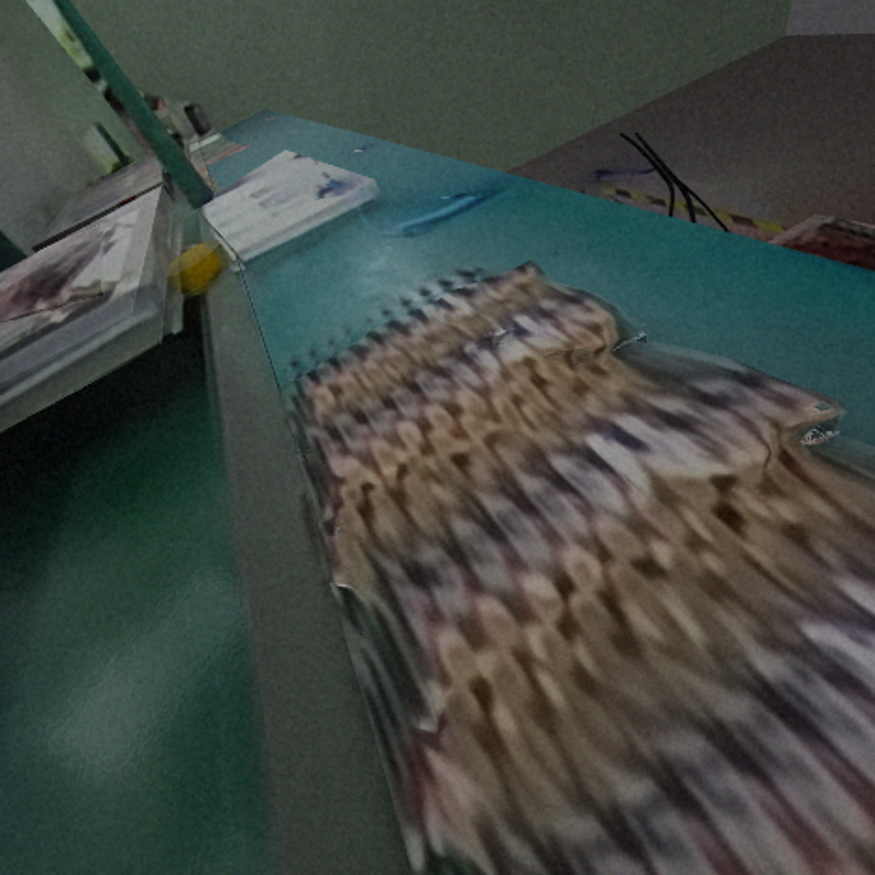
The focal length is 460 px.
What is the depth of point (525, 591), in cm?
14.5
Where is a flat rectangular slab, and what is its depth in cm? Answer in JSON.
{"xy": [10, 325], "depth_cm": 45.4}
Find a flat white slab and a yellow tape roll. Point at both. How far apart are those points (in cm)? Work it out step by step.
Flat white slab: pixel (266, 231), depth ≈ 58.0 cm
Yellow tape roll: pixel (188, 266), depth ≈ 57.5 cm
Gap across the image ≈ 10.7 cm
Depth gap = 58.0 - 57.5 = 0.5 cm
Distance = √(gap across the image² + depth gap²) = √(10.7² + 0.5²) = 10.7 cm
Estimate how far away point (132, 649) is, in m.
0.250
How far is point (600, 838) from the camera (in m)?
0.103
